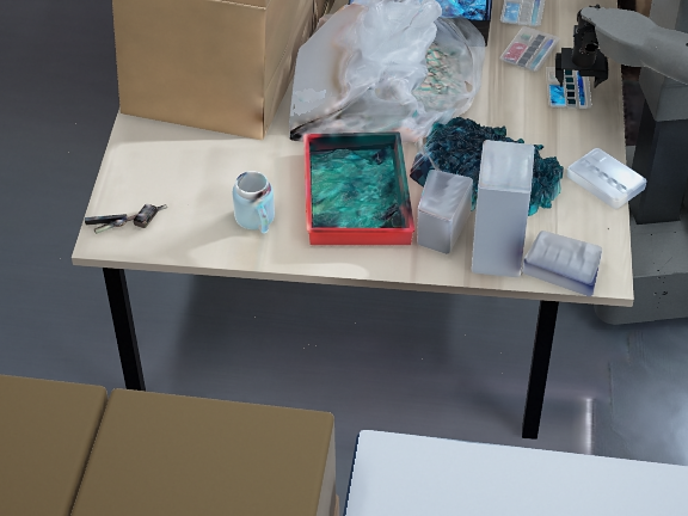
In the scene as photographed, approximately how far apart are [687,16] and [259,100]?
101.1 centimetres

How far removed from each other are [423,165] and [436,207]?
0.22 metres

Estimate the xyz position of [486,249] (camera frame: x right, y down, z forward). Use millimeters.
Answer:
(303, -19, 2965)

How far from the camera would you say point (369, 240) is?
10.088 feet

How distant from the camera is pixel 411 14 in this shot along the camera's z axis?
3.36 metres

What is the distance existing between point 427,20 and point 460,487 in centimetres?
154.8

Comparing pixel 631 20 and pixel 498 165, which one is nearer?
pixel 498 165

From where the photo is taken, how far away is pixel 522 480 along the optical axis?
2.04 m

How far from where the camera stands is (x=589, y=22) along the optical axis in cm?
319.6

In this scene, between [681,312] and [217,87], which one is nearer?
[217,87]

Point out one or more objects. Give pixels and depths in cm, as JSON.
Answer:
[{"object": "whitish plastic tray", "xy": [584, 172], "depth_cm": 320.8}, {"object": "grey plastic box", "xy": [452, 203], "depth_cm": 303.1}, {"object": "clear compartment tray", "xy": [587, 100], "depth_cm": 340.1}]

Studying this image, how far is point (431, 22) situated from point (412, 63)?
0.11m

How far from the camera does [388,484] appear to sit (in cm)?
203.5

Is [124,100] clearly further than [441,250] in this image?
Yes

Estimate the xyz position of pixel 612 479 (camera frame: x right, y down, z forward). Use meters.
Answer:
(0.392, 0.324, 2.038)

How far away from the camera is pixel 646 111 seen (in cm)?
359.9

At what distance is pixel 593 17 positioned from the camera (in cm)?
318.8

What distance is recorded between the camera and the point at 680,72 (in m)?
3.06
